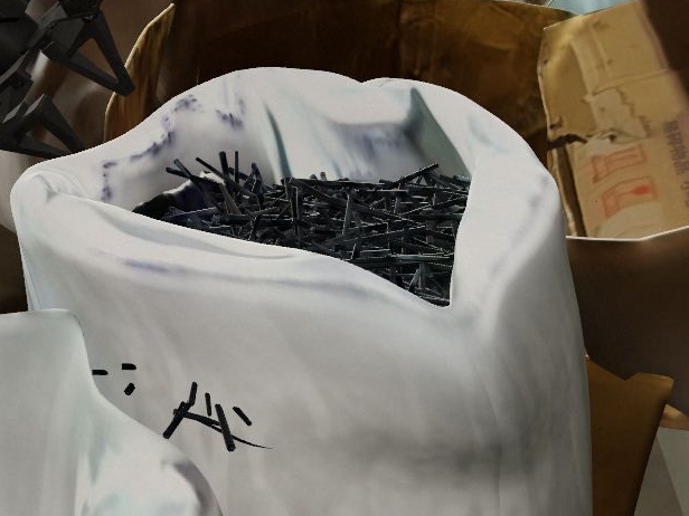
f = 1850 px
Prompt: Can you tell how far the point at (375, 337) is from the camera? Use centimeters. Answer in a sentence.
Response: The point at (375, 337) is at a depth of 106.1 cm.

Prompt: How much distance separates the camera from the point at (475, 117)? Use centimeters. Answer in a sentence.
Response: The range from the camera to the point at (475, 117) is 130.3 cm.

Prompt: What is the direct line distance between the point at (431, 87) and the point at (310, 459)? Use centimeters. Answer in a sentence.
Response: From the point at (431, 87) to the point at (310, 459) it is 34.4 cm.

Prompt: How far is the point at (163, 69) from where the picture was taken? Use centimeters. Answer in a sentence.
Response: The image puts the point at (163, 69) at a depth of 189.2 cm.

